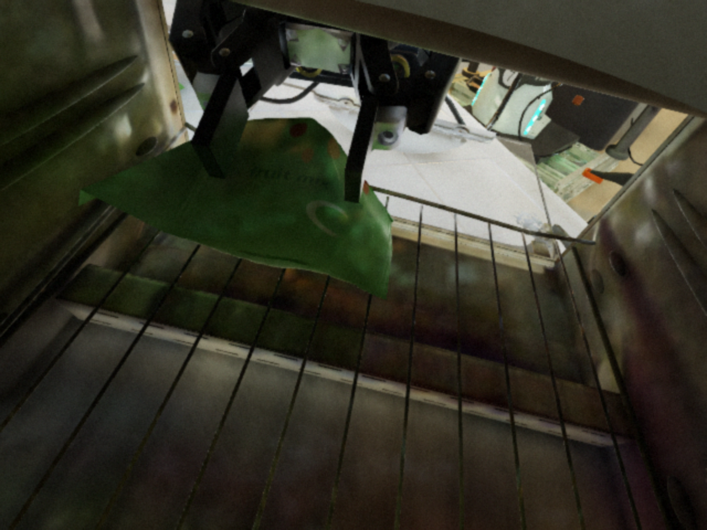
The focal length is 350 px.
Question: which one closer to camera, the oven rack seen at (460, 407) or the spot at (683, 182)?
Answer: The oven rack seen at (460, 407) is closer to the camera.

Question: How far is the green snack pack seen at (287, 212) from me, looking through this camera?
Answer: It's about 14.5 centimetres away.

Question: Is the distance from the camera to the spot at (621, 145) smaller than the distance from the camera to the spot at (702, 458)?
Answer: no

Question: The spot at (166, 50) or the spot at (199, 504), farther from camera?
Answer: the spot at (166, 50)

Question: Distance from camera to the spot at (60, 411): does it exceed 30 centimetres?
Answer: no

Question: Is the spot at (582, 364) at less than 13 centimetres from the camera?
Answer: no

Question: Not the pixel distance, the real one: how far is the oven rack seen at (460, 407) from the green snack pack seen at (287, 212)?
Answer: roughly 10.2 centimetres

